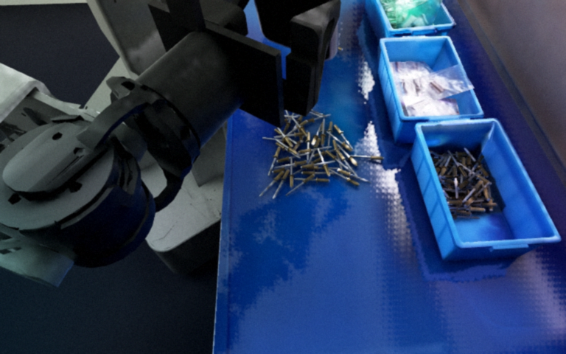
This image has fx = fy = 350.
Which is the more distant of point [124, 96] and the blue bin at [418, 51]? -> blue bin at [418, 51]
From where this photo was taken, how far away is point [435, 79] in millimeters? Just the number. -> 446
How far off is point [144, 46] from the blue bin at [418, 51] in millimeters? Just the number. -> 441
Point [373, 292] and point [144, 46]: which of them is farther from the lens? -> point [144, 46]
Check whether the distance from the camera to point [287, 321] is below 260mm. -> No.
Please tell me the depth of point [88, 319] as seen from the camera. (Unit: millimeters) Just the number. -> 1048
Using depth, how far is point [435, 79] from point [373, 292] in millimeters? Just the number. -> 278
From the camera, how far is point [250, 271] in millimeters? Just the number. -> 360
